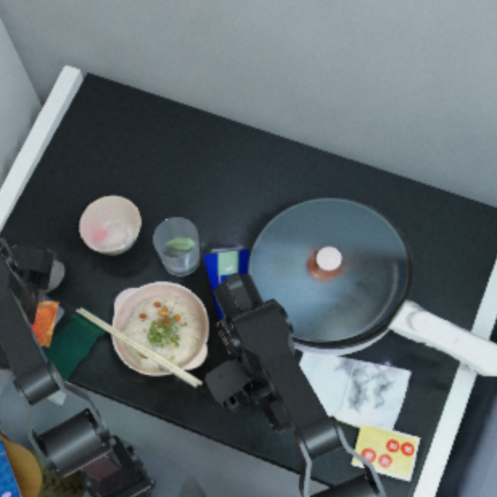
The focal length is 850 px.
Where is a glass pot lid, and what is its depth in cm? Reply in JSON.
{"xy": [328, 282], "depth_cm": 127.6}
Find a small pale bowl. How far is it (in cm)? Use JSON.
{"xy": [98, 221], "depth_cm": 150.1}
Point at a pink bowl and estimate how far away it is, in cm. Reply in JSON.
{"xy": [129, 296], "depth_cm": 140.6}
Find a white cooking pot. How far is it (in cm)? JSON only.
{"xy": [418, 328], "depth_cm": 124.7}
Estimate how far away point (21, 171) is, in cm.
157.2
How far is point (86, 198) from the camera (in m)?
1.535
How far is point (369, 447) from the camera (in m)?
1.310
